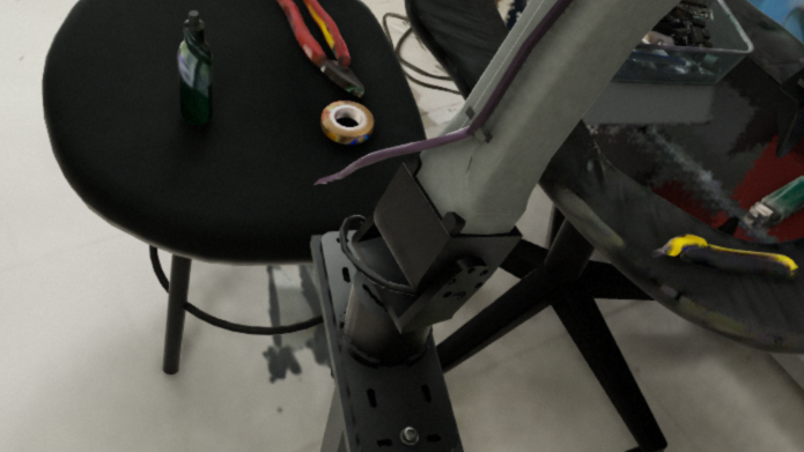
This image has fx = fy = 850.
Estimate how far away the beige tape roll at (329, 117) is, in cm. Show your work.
True span ≈ 5.1 cm
Edges: (320, 122), (373, 122)
Span in the image = 373 - 320 = 53 px
Depth = focal length × true span / span in the image = 850 × 5.1 / 53 = 81.8 cm
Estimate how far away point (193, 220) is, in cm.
72.2
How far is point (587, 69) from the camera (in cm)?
45.3
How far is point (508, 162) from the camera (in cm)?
48.9
